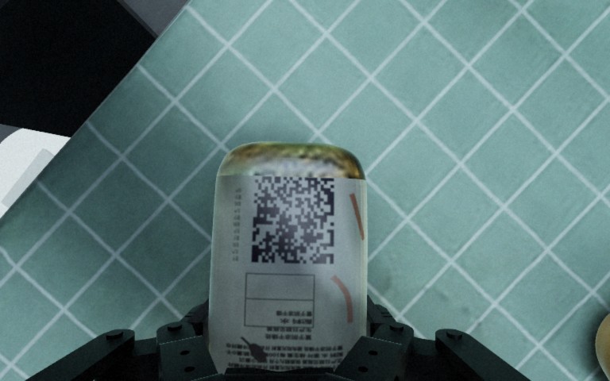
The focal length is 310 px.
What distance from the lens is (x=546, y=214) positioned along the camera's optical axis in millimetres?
193

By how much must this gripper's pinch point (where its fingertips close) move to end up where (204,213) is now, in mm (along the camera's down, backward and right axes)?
(-48, -37, -55)

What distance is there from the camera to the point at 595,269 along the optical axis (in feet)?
0.635

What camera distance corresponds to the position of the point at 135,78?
191mm

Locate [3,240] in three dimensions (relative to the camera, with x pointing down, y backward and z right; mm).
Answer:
(32, -192, -188)

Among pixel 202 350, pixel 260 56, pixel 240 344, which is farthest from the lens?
pixel 260 56

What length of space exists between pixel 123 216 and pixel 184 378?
0.484ft

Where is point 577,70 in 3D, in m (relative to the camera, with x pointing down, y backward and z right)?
(-0.075, -0.191, 0.169)

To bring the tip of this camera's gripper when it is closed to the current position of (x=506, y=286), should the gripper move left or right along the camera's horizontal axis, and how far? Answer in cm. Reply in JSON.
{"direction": "right", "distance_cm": 13.4}

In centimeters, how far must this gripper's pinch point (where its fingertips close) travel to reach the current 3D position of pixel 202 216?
8.2

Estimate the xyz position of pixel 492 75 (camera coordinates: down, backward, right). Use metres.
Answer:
(-0.071, -0.191, 0.116)

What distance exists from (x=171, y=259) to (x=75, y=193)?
71 millimetres

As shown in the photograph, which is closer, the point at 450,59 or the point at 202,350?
the point at 202,350

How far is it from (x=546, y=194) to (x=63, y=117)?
0.407m

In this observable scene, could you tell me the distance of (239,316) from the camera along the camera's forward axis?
0.111 metres

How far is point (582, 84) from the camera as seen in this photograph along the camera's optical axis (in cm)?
19.1

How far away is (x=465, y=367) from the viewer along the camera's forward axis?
0.089 meters

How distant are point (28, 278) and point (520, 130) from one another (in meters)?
0.320

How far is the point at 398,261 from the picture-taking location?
193 mm

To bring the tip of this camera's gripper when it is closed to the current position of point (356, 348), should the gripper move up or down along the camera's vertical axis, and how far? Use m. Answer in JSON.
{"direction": "up", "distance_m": 0.018}

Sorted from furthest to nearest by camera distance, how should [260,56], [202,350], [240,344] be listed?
1. [260,56]
2. [240,344]
3. [202,350]

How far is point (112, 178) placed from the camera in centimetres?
19.0

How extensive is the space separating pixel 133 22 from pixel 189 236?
0.209 m

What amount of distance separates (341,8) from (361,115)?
0.219ft

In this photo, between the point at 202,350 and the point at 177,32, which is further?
the point at 177,32

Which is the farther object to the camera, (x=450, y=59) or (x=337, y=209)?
(x=450, y=59)

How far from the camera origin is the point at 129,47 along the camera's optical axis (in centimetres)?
28.9
